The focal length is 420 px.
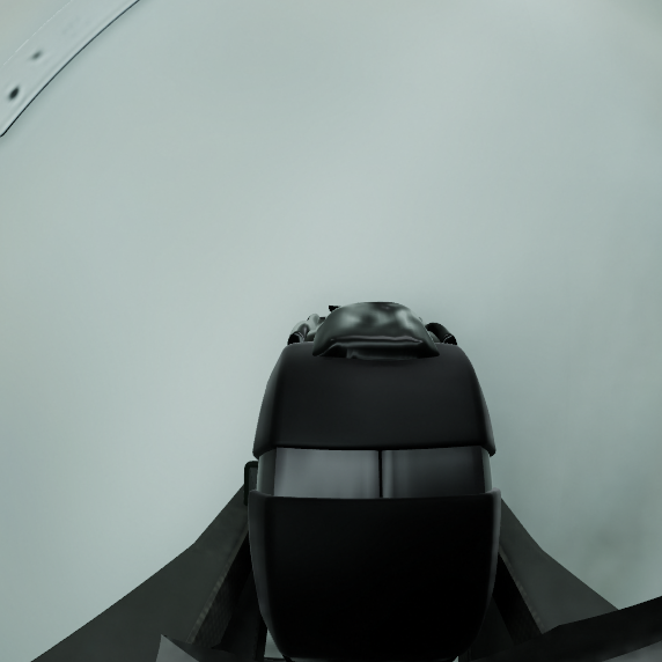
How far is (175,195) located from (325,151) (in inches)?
2.64

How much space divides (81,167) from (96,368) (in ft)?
0.327

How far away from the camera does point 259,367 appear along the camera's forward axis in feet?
0.492

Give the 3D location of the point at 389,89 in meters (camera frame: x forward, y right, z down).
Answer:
(0.170, 0.026, -0.111)

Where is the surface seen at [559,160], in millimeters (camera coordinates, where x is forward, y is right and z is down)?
(161, 105, -77)

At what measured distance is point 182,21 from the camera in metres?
0.186

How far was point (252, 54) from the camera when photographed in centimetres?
17.8

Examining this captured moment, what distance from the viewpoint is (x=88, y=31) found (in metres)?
0.189

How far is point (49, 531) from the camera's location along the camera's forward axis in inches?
5.52

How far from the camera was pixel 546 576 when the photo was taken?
0.183ft

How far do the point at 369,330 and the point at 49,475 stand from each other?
157 millimetres

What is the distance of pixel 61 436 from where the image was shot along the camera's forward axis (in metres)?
0.148

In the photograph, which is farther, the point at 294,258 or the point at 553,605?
the point at 294,258

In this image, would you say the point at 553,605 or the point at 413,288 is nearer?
the point at 553,605

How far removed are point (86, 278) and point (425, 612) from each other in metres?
0.172

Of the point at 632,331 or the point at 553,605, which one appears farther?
the point at 632,331

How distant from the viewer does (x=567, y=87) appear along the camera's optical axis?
6.66 inches
